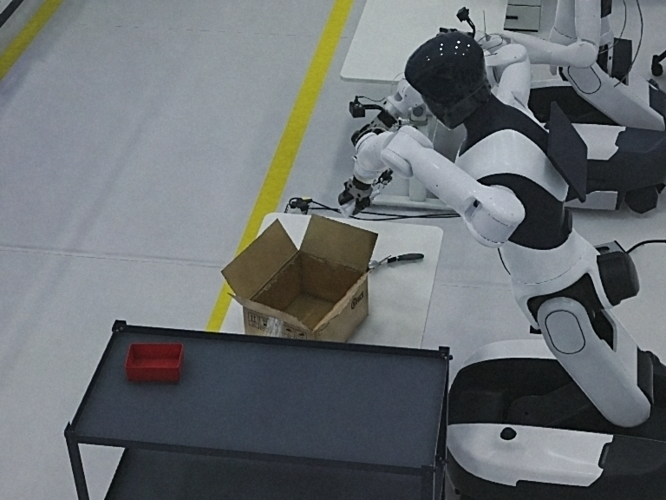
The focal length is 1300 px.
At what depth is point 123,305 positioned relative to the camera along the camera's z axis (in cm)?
493.9

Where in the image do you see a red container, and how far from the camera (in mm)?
(151, 355), 3058 mm

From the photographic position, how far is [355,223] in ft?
13.89

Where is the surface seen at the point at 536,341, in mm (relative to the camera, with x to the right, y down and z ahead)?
(656, 295, 4180)

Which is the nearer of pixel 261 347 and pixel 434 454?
pixel 434 454

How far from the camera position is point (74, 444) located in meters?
2.85

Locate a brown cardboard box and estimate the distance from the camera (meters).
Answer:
(337, 289), 3.852 meters

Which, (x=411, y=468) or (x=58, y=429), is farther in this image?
(x=58, y=429)

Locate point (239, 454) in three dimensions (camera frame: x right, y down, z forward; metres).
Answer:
(-0.201, 0.440, 2.790)

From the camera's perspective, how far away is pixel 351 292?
3.58 m

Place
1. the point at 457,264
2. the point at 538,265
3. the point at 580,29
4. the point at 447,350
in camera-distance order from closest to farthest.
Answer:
the point at 447,350
the point at 538,265
the point at 580,29
the point at 457,264

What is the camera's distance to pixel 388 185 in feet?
18.23

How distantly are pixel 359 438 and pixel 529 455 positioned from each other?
1077mm

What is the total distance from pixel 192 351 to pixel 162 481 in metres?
0.37

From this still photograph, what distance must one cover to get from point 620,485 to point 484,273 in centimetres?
145.9

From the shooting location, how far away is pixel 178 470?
10.639ft

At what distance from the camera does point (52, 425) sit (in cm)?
441.3

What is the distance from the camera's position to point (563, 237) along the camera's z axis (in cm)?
352.3

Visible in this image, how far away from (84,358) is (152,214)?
3.035 ft
